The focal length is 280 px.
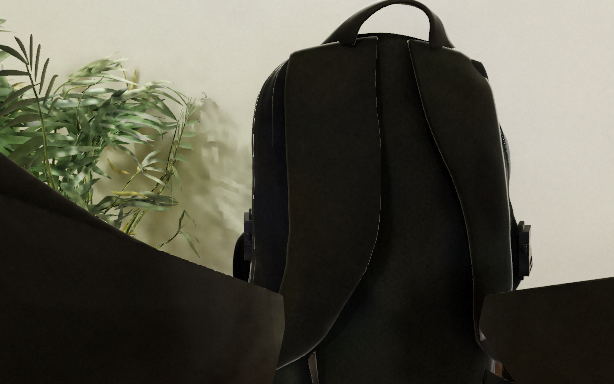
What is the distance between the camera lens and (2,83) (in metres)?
0.322

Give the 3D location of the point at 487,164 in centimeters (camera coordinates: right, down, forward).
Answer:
(15.7, -2.4, 23.2)

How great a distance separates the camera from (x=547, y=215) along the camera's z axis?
1.282 feet

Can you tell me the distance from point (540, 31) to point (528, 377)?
410 mm

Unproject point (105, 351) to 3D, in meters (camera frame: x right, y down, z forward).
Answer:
(-0.015, 0.012, 0.022)

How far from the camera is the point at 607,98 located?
320mm

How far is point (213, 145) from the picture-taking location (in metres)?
0.481

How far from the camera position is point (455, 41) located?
339 mm

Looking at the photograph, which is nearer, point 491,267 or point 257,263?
point 491,267

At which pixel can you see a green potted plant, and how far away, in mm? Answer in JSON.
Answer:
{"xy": [81, 150], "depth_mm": 309}

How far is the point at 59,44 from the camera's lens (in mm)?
475

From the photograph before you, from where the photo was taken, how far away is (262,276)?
0.332m

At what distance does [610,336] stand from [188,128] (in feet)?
1.684

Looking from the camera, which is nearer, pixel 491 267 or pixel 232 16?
pixel 491 267

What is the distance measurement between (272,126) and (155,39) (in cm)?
30.3

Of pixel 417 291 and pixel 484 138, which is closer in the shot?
pixel 484 138

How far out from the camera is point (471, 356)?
0.280m

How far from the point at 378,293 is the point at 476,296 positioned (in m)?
0.096
